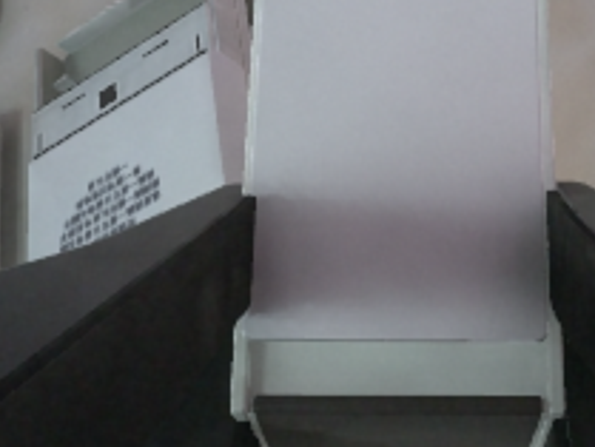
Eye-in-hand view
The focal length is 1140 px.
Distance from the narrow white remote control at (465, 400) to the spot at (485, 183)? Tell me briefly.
approx 0.7 inches
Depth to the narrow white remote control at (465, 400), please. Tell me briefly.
Somewhere near 3.8 inches.
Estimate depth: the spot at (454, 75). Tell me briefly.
Roughly 4.1 inches.
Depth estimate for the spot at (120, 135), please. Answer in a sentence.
Its depth is about 9.3 inches.
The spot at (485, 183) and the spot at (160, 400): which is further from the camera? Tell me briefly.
The spot at (485, 183).
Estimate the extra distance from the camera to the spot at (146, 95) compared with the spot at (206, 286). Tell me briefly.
Estimated 6.2 inches.
